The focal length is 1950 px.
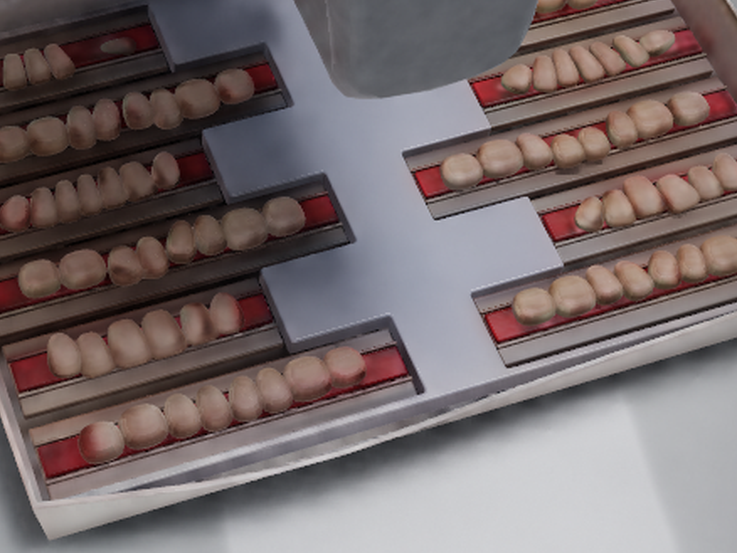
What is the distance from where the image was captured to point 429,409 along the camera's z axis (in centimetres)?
43.2

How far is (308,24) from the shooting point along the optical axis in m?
0.386

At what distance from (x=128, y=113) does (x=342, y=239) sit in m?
0.059

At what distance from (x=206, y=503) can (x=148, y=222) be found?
0.234 feet

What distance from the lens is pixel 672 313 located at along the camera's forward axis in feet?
1.474

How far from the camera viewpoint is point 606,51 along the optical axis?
484 mm

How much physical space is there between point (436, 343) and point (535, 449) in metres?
0.031

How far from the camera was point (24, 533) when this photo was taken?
409mm

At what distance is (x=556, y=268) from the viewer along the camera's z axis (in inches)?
17.70

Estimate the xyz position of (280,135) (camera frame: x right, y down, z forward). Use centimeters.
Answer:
(-2.1, -3.3, 46.2)

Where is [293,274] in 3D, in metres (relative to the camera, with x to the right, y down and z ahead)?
(-0.017, 0.000, 0.441)

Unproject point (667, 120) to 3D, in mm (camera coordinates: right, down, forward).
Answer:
(71, -37, 472)

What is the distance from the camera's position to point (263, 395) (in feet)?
1.384

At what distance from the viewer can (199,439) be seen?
419 mm

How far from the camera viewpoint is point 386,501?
422mm

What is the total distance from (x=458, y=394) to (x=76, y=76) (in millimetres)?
123
